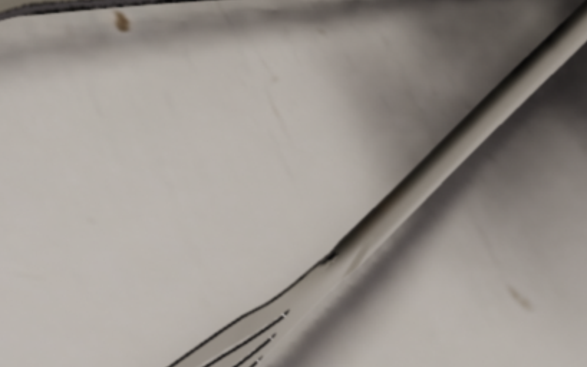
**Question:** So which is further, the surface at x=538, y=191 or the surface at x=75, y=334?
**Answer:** the surface at x=538, y=191

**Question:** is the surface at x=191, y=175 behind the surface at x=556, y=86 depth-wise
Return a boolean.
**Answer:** false

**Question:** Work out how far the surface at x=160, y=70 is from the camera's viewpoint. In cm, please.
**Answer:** 45.1 centimetres

